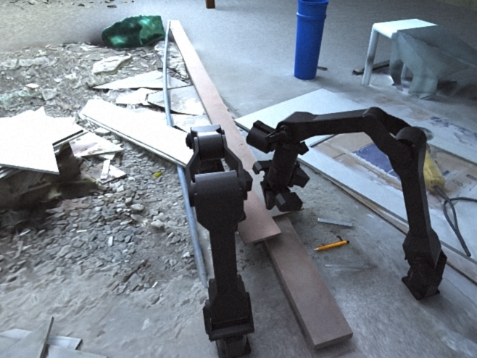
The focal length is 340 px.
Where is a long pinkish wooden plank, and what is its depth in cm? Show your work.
Location: (316, 298)
Opposite edges: (286, 291), (320, 274)
Span in the image = sqrt((320 - 286)**2 + (291 - 274)**2) = 38 px
Actual span ~ 9.1 cm
Depth = focal length * actual span / span in the image = 340 * 9.1 / 38 = 81.4 cm
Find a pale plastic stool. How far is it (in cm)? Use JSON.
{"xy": [444, 48], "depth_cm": 173.0}
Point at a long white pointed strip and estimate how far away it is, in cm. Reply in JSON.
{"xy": [172, 139], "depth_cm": 125.2}
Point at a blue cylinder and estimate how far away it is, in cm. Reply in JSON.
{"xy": [309, 21], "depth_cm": 169.0}
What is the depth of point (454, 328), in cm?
75.1
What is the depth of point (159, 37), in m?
2.213
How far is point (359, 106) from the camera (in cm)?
159.7
